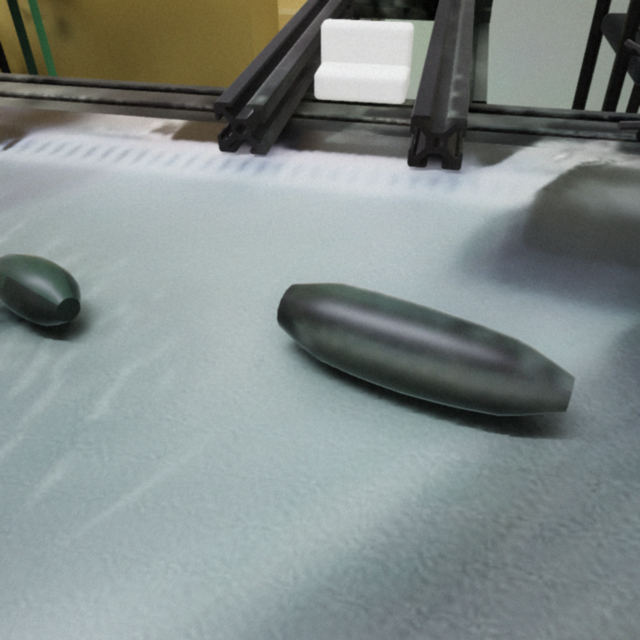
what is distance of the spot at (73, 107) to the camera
0.440 m
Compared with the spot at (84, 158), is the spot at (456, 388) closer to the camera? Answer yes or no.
Yes
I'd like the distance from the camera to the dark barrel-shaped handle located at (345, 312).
0.213 m
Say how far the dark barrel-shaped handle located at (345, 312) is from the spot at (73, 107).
0.325 m
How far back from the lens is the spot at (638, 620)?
0.160 m
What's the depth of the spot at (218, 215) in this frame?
0.320 m
